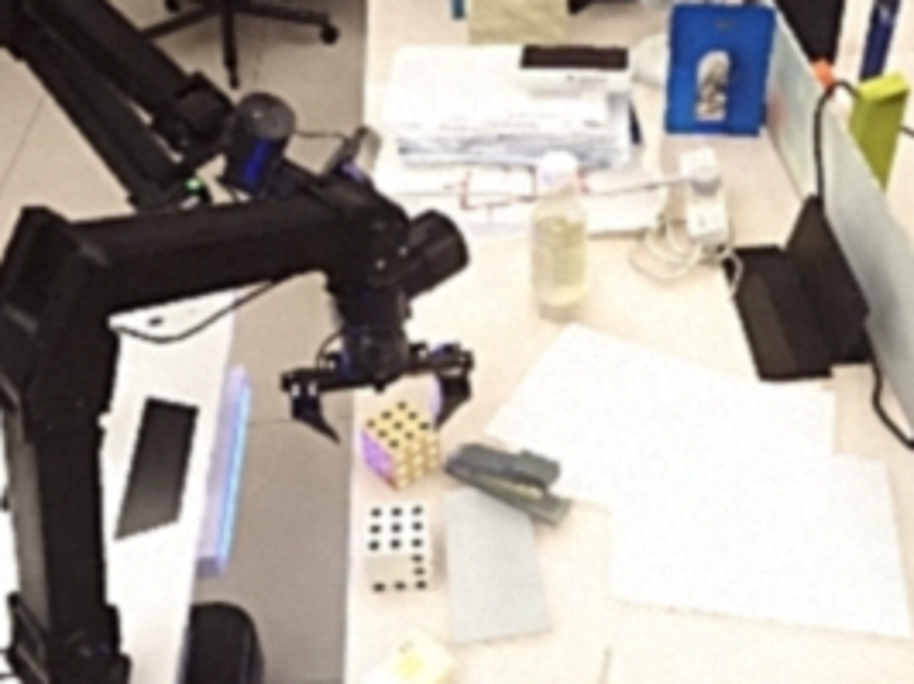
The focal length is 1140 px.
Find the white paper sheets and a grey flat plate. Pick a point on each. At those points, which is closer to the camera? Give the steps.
White paper sheets: at (603, 386), depth ≈ 124.3 cm
Grey flat plate: at (493, 548), depth ≈ 107.4 cm
Comparison: 107.4 < 124.3
Closer: grey flat plate
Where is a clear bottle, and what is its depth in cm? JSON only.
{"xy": [561, 293], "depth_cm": 130.7}
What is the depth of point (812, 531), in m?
1.086
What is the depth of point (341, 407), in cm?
229.4
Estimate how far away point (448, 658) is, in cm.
95.8
